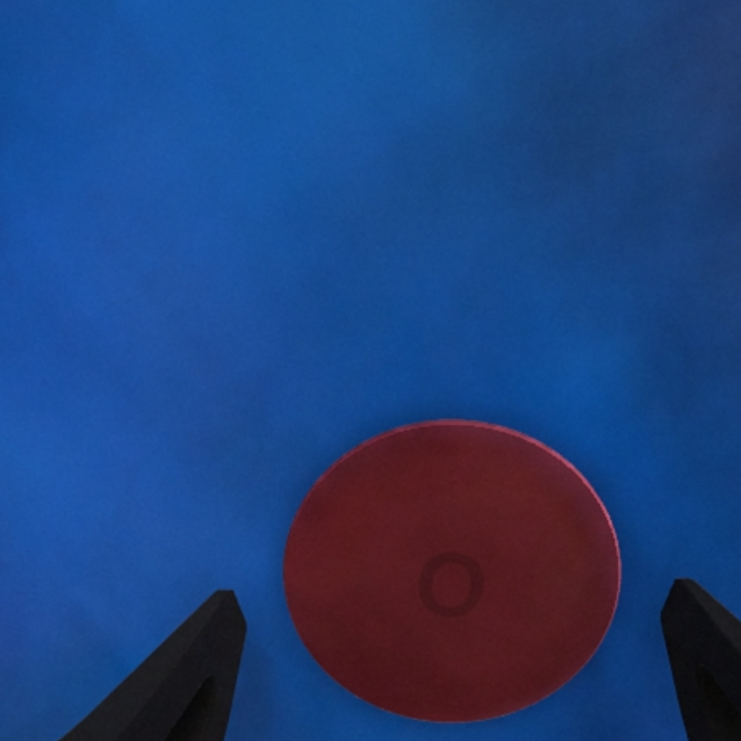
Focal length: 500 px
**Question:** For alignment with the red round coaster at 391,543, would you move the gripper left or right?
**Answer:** Left.

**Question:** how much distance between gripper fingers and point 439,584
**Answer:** Around 2.9 centimetres.

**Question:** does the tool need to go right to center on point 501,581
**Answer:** Yes.

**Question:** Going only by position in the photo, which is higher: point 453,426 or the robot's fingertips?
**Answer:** Point 453,426.

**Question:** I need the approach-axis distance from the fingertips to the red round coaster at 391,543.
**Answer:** Around 2.3 centimetres.

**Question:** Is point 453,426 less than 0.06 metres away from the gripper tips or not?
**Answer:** Yes.

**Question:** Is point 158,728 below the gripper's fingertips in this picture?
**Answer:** Yes.

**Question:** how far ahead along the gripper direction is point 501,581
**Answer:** Around 1.9 centimetres.

